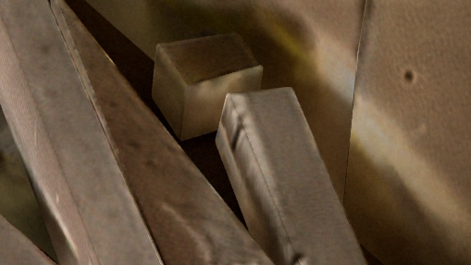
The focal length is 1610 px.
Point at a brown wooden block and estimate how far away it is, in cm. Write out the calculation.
Location: (215, 59)
Edge pixels: (151, 94), (261, 79)
Span in the image = √((261 − 151)² + (94 − 79)²) = 111 px
Actual span ≈ 3.7 cm
Distance from the camera = focal length × actual span / span in the image = 1610 × 3.7 / 111 = 53.7 cm
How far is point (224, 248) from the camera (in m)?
0.432
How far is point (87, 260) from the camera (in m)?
0.426
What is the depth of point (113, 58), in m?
0.533
